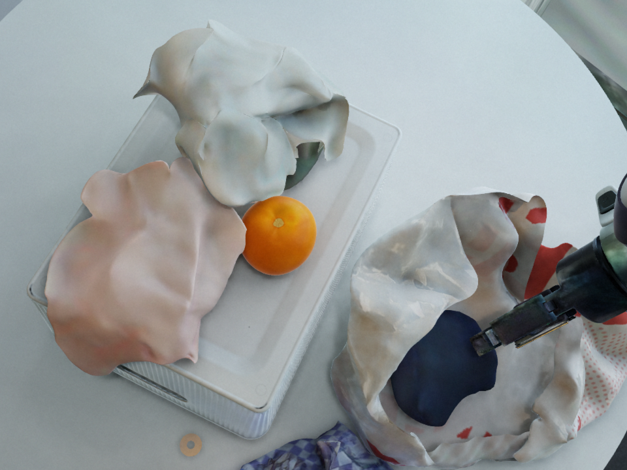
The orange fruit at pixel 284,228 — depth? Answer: 60.2 cm.
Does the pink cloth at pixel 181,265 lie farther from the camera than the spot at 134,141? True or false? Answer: False.
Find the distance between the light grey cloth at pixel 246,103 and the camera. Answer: 58.8 cm.
